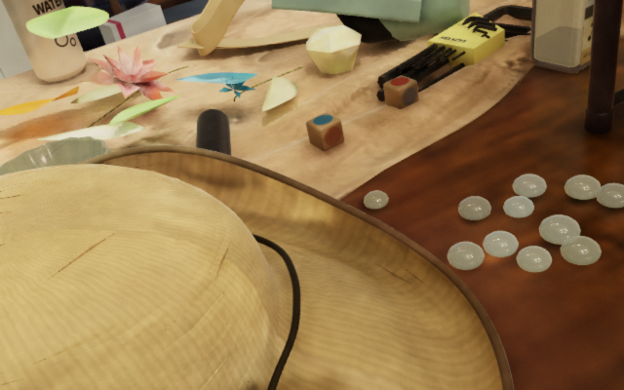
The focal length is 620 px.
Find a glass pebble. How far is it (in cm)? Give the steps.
Position in the image: (511, 210)
Opposite edges: (503, 206), (534, 206)
Size in the image = 534 − 503 = 31 px
Actual size ≈ 1.7 cm
Distance = focal length × actual size / size in the image = 620 × 1.7 / 31 = 34.0 cm
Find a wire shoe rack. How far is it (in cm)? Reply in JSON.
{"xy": [598, 79], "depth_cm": 39.0}
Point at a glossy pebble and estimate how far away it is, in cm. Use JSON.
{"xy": [580, 187], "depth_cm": 35.6}
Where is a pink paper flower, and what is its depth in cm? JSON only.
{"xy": [139, 78], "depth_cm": 53.4}
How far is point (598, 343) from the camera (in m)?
0.28
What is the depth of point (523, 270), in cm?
32.2
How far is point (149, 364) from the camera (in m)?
0.17
